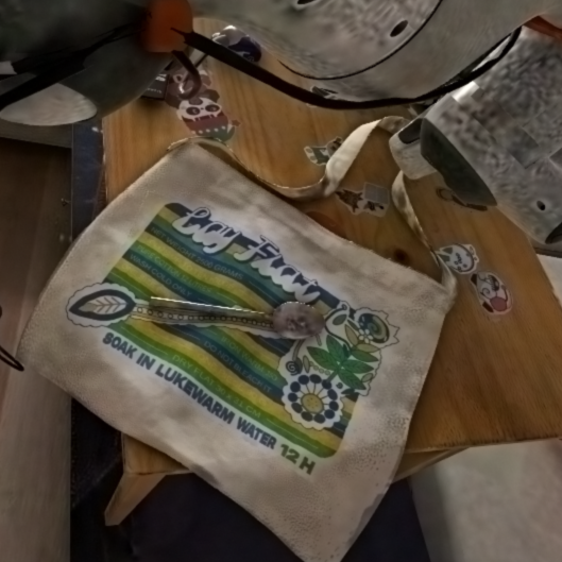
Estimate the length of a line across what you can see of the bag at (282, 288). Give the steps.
Actual size ~ 34.3 cm
Endpoints: (131, 183), (422, 386)
Size in pixels = sqrt((422 - 131)**2 + (386 - 183)**2) = 355 px
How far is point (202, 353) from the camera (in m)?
0.510
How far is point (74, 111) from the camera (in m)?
0.254
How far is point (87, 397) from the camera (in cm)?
48.6
